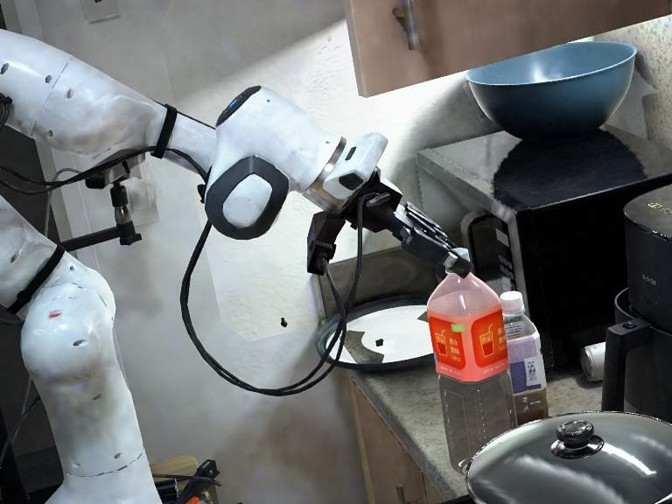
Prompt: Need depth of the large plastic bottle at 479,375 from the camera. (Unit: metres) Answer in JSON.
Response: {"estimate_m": 1.65}

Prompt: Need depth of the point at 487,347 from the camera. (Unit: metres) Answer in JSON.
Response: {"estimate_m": 1.65}

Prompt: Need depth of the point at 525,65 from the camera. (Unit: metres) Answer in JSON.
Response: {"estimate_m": 2.41}

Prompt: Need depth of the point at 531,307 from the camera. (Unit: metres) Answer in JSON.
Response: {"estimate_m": 1.98}

